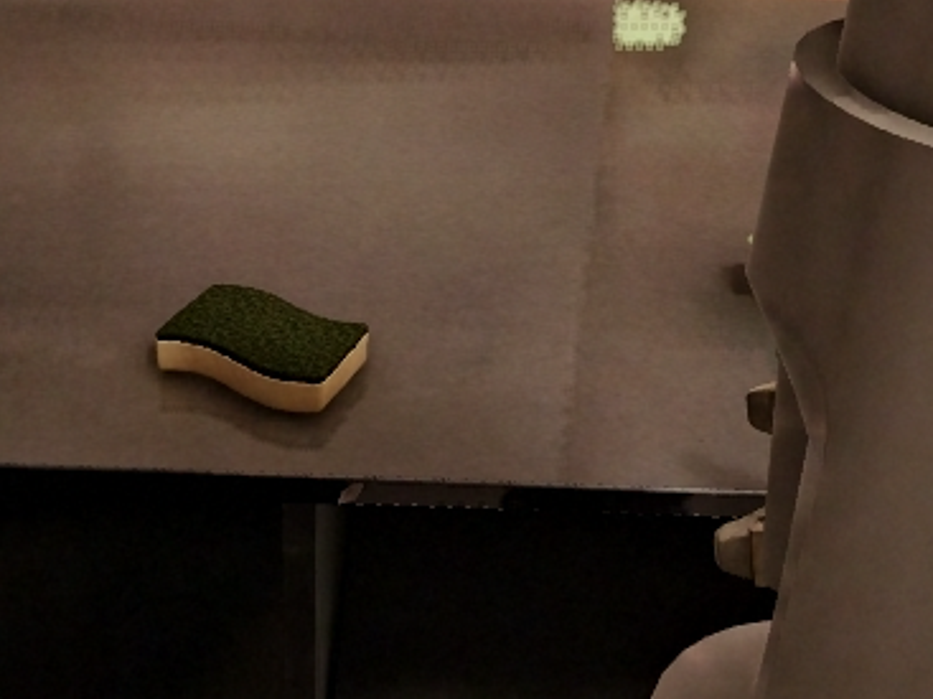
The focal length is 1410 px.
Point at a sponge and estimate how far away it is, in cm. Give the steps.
Pixel: (227, 336)
Edge pixels: (171, 317), (350, 376)
Apparent span = sqrt((350 - 171)^2 + (376 - 317)^2) = 188 px
True span ≈ 11.4 cm
Depth = focal length * true span / apparent span = 1410 * 11.4 / 188 = 85.5 cm
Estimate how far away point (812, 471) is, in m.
0.412
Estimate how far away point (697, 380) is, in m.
0.900
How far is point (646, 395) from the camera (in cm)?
88.1
